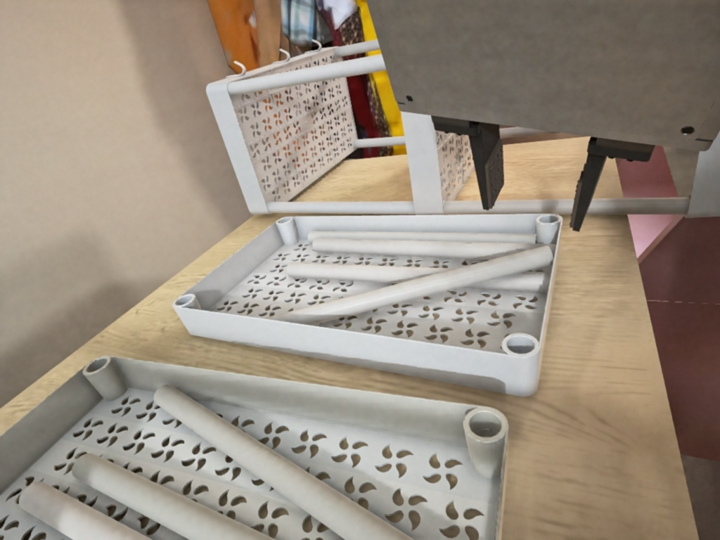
Estimate depth: point (x=676, y=41).
Answer:
5.7 inches
Estimate depth: the white tube at (x=424, y=249).
Answer:
16.9 inches
Estimate depth: point (x=643, y=142).
Answer:
7.2 inches
Estimate depth: the white perforated tray at (x=209, y=297).
Answer:
17.5 inches
